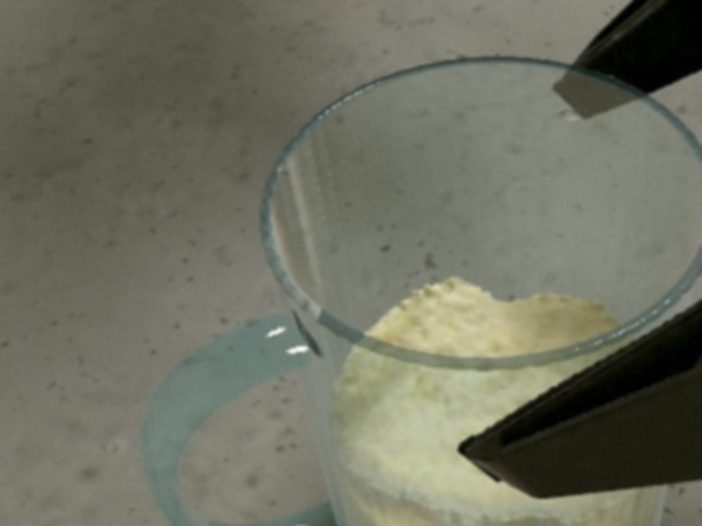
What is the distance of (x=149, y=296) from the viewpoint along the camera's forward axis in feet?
1.362

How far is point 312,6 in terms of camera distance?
19.94 inches

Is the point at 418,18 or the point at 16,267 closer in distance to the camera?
the point at 16,267

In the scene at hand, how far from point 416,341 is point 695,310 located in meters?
0.119

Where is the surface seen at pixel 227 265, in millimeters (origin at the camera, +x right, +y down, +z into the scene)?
(-34, 1, 421)

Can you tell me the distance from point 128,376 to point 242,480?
0.159 ft

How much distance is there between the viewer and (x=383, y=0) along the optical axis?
0.505 m

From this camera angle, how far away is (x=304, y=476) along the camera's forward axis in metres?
0.366

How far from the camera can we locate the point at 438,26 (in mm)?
492

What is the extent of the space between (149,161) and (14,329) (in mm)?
74

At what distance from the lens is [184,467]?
0.371m

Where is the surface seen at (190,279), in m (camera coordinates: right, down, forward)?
(-0.044, 0.005, 0.419)

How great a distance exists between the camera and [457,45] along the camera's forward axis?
484mm

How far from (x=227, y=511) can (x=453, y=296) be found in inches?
3.14

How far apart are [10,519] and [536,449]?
18.0 centimetres

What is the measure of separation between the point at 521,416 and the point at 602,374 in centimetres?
1.7

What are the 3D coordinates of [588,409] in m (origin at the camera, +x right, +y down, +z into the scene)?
(0.036, 0.022, 0.228)

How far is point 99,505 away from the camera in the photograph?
1.198 feet

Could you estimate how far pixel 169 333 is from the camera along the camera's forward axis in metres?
0.404
